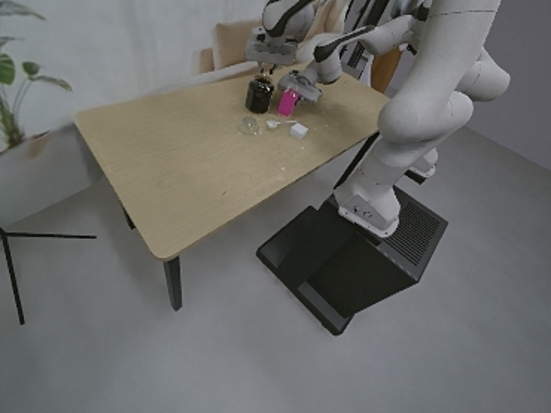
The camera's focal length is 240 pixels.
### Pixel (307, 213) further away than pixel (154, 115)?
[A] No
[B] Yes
[B]

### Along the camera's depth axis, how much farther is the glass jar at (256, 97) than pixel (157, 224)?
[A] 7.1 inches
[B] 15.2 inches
[B]

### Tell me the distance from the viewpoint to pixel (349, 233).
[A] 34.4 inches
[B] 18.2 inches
[A]

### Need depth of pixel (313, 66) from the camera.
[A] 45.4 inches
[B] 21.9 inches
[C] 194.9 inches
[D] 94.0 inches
[A]

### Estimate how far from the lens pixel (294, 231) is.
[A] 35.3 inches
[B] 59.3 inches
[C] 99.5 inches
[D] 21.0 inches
[B]

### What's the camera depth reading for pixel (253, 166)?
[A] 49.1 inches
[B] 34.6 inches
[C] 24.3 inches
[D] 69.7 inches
[B]

